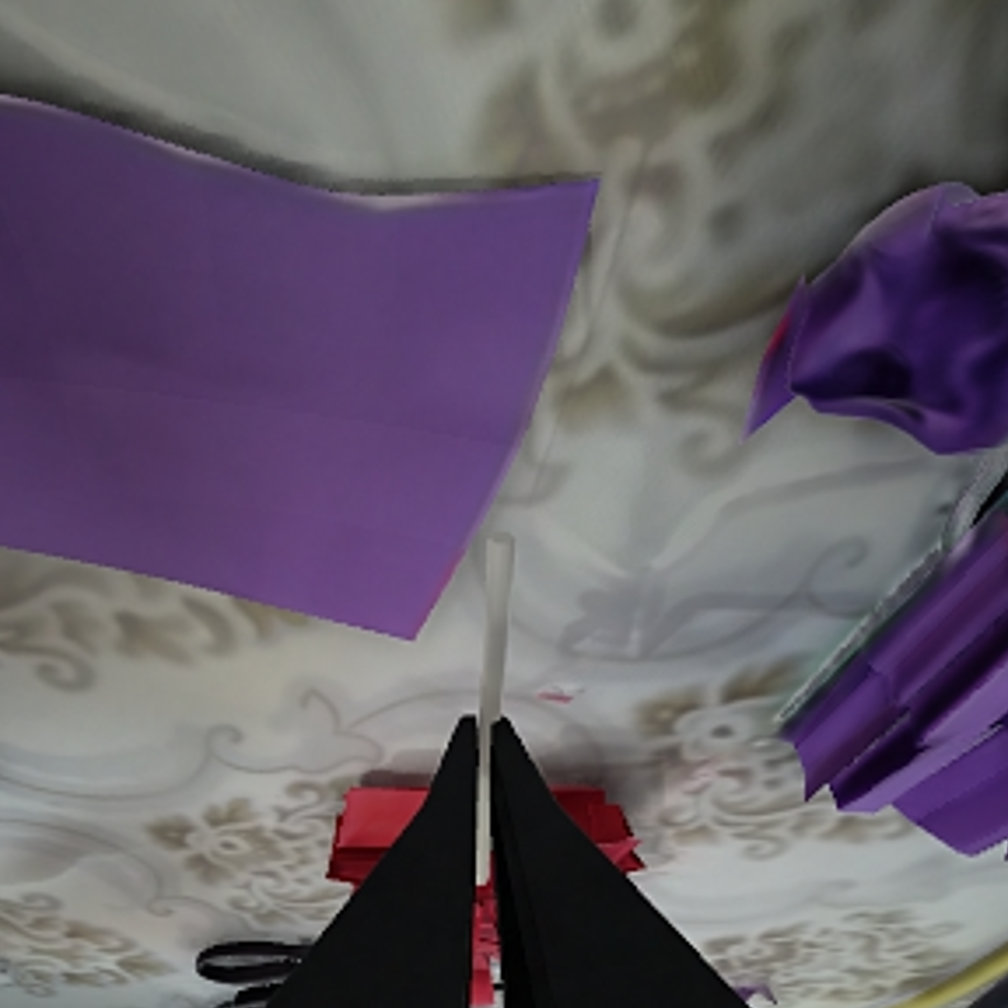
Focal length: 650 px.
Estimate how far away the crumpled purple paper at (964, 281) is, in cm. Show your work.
Actual span ≈ 5.0 cm
Opposite edges: (964, 185), (964, 455)
Span in the image = 455 - 185 = 270 px
Distance = focal length * actual span / span in the image = 650 * 5.0 / 270 = 12.0 cm
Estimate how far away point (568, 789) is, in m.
0.26
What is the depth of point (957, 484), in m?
0.18
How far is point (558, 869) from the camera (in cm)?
7.9
